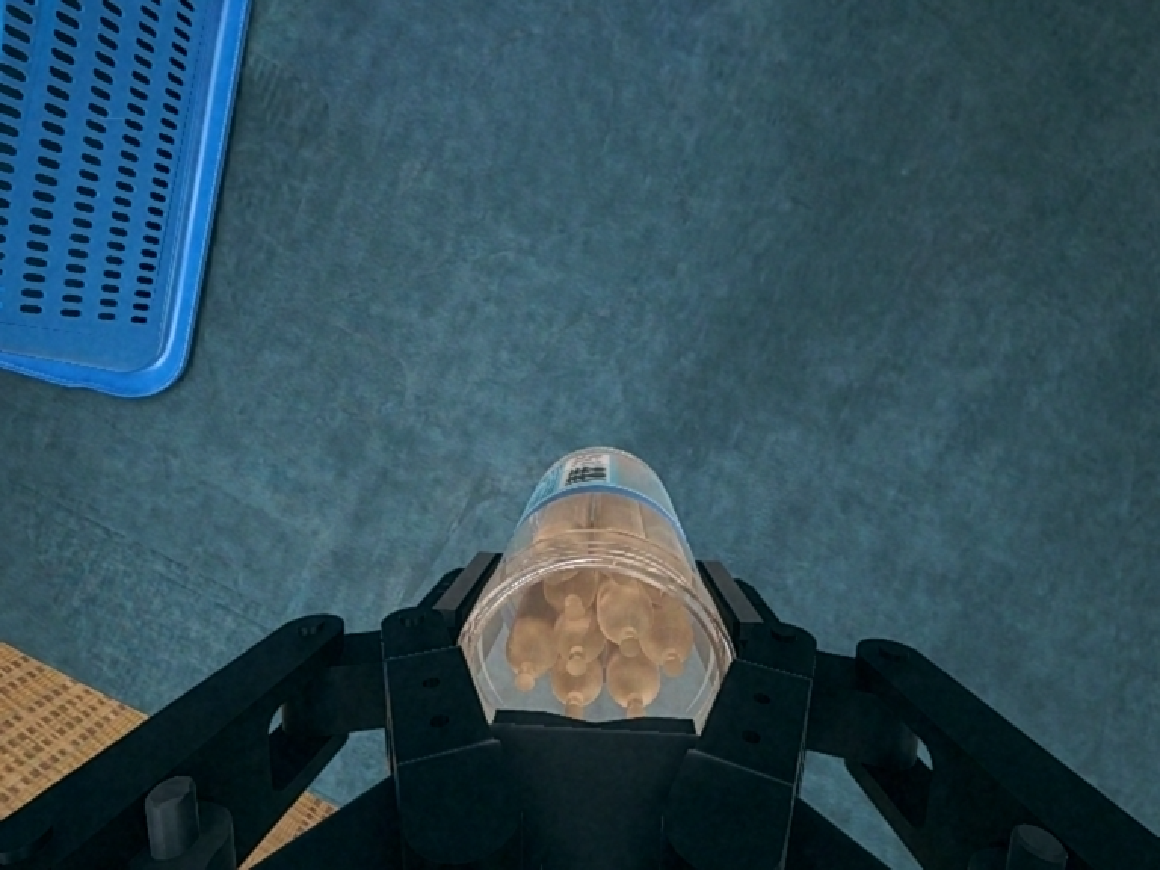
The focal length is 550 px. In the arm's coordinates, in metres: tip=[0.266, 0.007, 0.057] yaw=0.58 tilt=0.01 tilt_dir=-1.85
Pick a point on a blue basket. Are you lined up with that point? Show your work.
Blue basket: pixel (189, 216)
Spot straight below the gripper: (599, 528)
Offset right in the image ≈ -0.244 m
Offset up in the image ≈ 0.135 m
Image right, in the arm's axes = (cos(yaw), sin(yaw)) = (cos(0.58), sin(0.58)) = (0.836, 0.548)
Image up, in the arm's axes = (-sin(yaw), cos(yaw)) = (-0.548, 0.836)
Move = offset right × image right + offset up × image up = -0.244 × (0.836, 0.548) + 0.135 × (-0.548, 0.836) = (-0.278, -0.021) m
Goal = tip + move = (0.266, 0.007) + (-0.278, -0.021) = (-0.012, -0.014) m
Distance to move = √((-0.278)² + (-0.021)²) = 0.279 m
Lined up (within 0.02 m)? 0.279 ≥ 0.02, so no
